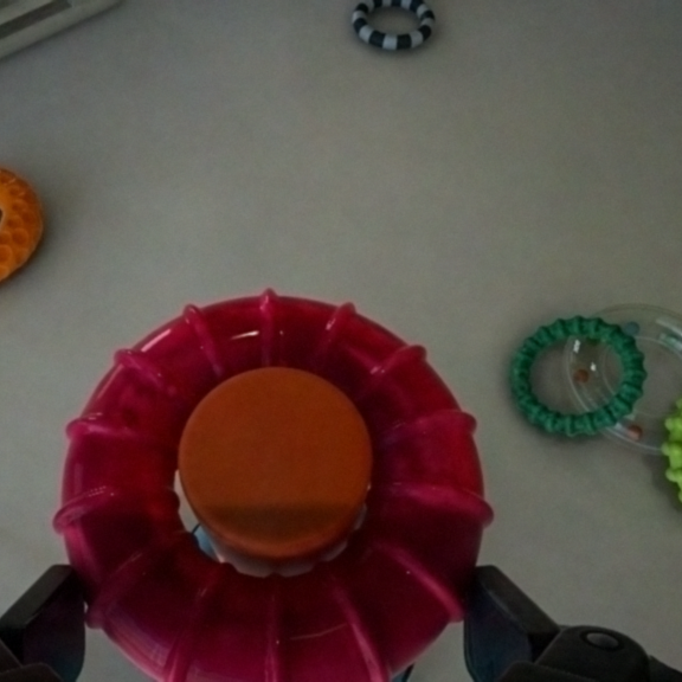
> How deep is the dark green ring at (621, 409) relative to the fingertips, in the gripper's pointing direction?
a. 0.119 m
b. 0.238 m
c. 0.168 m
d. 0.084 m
c
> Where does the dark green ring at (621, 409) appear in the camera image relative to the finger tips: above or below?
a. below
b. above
b
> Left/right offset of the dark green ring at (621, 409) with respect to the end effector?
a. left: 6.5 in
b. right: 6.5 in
b
